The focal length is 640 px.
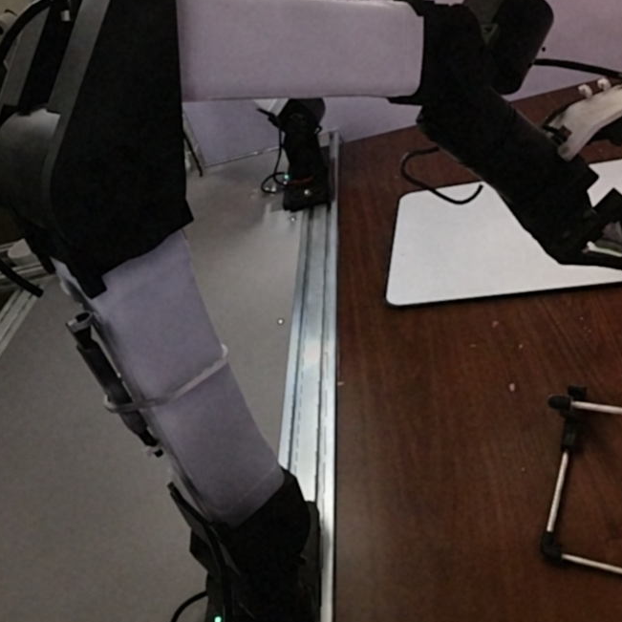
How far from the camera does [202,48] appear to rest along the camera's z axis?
0.968ft

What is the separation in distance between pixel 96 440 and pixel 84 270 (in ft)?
1.71

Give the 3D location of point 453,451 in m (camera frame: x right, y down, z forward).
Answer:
(0.134, 0.132, 0.603)

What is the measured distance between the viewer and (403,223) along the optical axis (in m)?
0.94

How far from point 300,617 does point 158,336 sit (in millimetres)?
271

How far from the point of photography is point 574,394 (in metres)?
0.58

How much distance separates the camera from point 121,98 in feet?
0.86

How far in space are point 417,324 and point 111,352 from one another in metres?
0.48

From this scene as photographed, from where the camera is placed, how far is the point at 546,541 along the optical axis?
0.50 meters

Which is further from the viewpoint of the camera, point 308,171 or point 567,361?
point 308,171

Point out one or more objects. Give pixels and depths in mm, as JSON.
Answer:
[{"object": "whiteboard stand", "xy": [568, 407], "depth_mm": 464}]

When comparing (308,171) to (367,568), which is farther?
(308,171)

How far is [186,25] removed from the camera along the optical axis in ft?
0.94

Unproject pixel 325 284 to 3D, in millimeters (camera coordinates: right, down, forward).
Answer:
(20, -38, 900)

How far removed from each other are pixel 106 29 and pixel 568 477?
1.619 ft

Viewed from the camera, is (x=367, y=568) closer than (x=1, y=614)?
Yes

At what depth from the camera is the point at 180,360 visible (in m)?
0.35

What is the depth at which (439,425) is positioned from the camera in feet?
2.07
